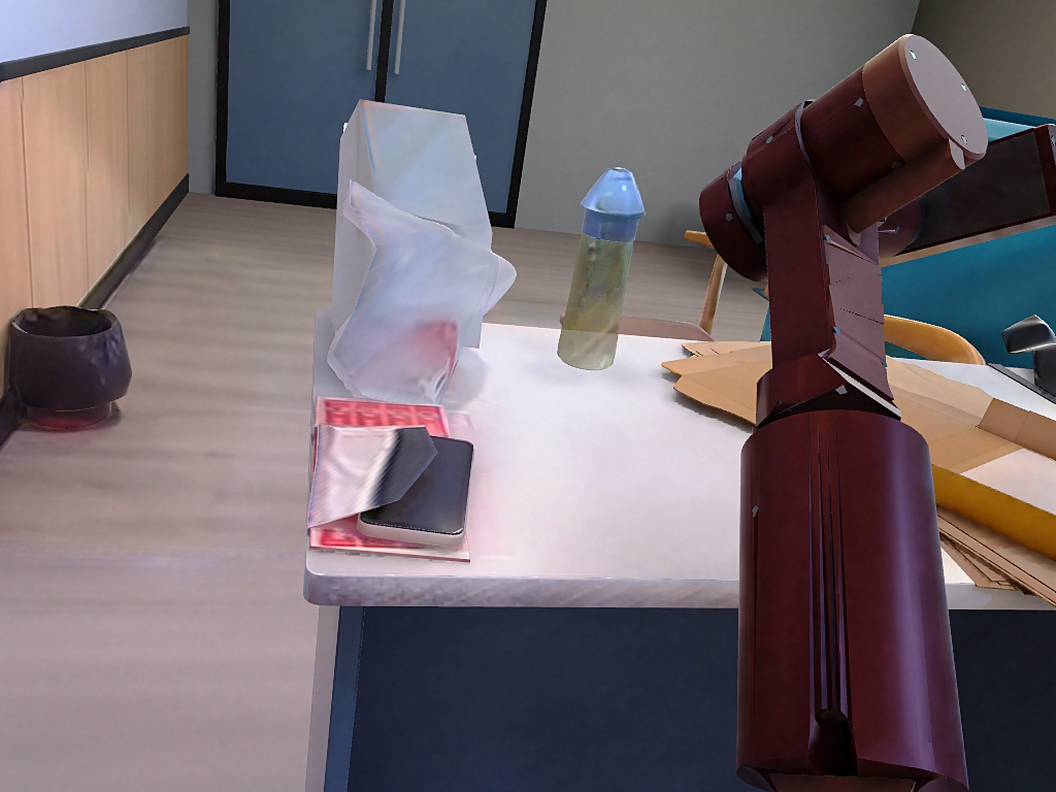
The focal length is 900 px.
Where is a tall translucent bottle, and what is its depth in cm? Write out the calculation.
Location: (584, 318)
Opposite edges: (583, 369), (605, 240)
Apparent span = √((605 - 583)² + (369 - 240)²) = 131 px
Physical span ≈ 14.8 cm
Depth = focal length · physical span / apparent span = 900 · 14.8 / 131 = 101.7 cm
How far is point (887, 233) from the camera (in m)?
0.440
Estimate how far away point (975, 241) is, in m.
0.514
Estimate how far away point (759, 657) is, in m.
0.252
